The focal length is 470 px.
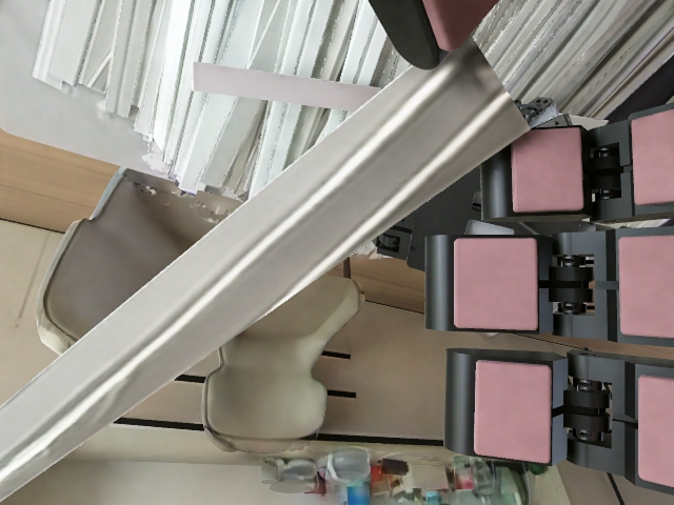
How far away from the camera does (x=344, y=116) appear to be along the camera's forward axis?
22.17 inches

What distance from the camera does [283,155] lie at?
0.624 meters

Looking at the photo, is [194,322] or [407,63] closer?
[194,322]

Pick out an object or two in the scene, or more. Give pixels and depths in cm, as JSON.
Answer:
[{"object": "long flat strip", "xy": [334, 99], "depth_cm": 52.6}]

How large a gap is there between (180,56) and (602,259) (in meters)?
0.554

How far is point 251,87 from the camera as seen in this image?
504mm

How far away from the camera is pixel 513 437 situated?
11.6cm

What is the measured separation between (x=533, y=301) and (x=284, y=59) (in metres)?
0.482

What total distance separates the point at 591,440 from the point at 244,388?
1.707 metres

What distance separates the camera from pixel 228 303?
155 millimetres

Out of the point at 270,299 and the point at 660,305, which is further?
the point at 270,299

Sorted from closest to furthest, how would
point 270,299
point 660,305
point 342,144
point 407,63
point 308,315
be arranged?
point 660,305 < point 342,144 < point 270,299 < point 407,63 < point 308,315

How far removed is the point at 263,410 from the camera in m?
1.719

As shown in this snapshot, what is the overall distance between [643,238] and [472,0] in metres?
0.067

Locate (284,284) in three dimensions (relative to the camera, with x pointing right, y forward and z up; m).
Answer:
(-0.017, 0.153, -0.010)

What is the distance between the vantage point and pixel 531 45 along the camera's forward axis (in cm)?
50.1

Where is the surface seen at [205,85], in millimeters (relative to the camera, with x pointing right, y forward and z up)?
(-139, 497, 178)

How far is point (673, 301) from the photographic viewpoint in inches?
4.18
